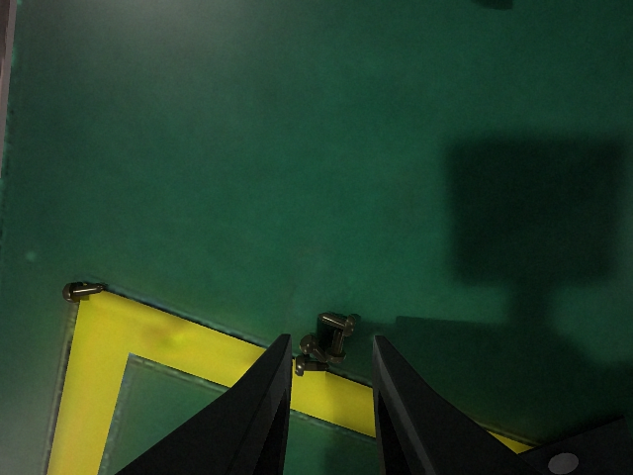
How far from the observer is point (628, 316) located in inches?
5.01

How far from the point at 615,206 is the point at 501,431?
0.299 feet

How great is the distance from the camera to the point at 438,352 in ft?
0.444

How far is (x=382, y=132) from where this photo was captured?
109mm

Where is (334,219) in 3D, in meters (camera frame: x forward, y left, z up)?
(0.119, -0.006, 0.006)

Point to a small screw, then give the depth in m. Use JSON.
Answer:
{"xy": [338, 322], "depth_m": 0.127}

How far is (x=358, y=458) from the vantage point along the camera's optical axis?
0.156 metres

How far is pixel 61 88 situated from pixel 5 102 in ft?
0.058

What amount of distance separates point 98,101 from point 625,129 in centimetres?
14.6

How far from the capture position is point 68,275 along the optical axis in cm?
13.0

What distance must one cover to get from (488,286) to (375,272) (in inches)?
1.44

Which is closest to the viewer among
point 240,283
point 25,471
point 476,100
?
point 476,100

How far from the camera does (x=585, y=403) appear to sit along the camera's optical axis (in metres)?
0.141

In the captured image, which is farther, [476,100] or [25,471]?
[25,471]

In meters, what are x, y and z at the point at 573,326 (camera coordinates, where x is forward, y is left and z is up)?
(0.129, -0.086, -0.029)

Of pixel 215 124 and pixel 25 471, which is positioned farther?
pixel 25 471

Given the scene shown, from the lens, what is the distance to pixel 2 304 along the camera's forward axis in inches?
5.31

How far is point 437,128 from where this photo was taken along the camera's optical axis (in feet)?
0.353
